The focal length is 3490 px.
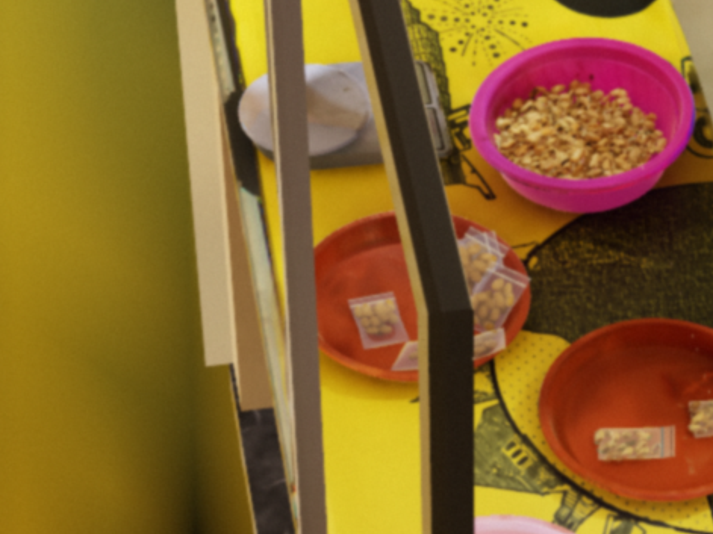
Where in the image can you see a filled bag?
[376, 332]

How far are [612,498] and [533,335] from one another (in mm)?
244

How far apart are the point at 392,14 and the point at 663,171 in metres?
1.800

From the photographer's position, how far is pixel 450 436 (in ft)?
6.601

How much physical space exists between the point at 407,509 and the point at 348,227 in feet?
1.268

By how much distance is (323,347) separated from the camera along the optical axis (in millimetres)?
3671

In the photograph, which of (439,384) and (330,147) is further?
(330,147)

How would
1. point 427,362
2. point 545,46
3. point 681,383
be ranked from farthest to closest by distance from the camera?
point 545,46 > point 681,383 > point 427,362

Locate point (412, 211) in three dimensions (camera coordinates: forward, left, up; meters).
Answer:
(1.997, -0.032, 0.032)

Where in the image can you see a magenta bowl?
(666, 91)

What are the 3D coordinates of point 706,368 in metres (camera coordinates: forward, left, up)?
(3.670, -0.368, -0.107)

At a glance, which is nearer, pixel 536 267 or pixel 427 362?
pixel 427 362

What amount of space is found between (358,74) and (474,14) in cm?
18.8

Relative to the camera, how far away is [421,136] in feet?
6.696

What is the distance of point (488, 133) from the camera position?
3.855 meters

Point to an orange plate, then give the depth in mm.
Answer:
(601,384), 3658 mm

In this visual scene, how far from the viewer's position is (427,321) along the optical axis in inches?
76.49

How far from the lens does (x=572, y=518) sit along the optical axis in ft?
11.589

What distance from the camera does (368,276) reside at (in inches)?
148.88

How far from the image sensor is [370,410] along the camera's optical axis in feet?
11.957
